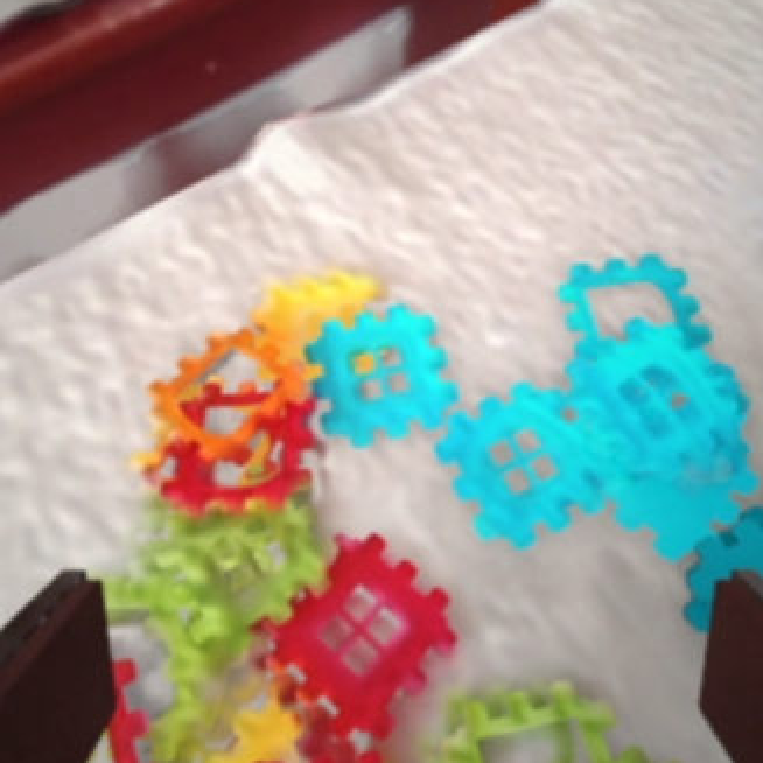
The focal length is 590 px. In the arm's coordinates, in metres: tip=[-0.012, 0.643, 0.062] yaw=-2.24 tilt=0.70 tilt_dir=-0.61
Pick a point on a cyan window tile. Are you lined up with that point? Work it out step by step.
Cyan window tile: at (341, 379)
Where the gripper would land if lowered straight down: (417, 655)
Error right in the image ≈ -0.028 m
Error up in the image ≈ 0.098 m
Image right, in the arm's axes = (cos(yaw), sin(yaw)) = (cos(-2.24), sin(-2.24)) = (-0.620, -0.784)
Image up, in the arm's axes = (-sin(yaw), cos(yaw)) = (0.784, -0.620)
Move = error right × image right + error up × image up = -0.028 × (-0.620, -0.784) + 0.098 × (0.784, -0.620) = (0.094, -0.039) m
New position = tip + move = (-0.012, 0.643) + (0.094, -0.039) = (0.082, 0.604) m
Distance to move = √(0.094² + (-0.039)²) = 0.102 m
Lined up (within 0.02 m)? 0.102 ≥ 0.02, so no
